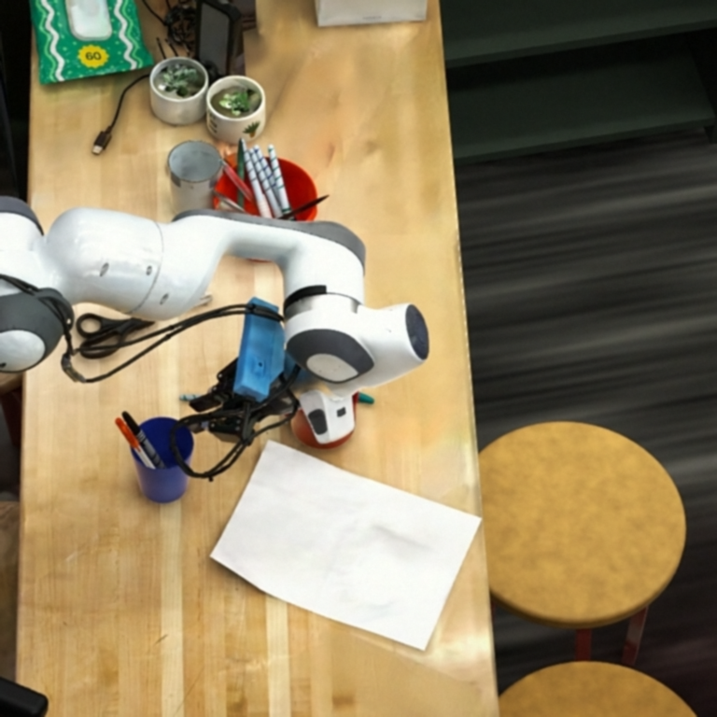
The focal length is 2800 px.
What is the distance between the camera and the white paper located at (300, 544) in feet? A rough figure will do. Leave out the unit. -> 12
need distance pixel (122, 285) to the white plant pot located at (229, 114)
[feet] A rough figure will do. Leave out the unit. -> 3
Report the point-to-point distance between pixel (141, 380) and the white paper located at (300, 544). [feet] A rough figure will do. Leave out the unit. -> 1
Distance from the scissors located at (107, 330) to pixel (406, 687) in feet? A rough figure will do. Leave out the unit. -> 2
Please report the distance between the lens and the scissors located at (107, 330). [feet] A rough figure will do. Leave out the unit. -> 12
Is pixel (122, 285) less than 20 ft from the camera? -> yes
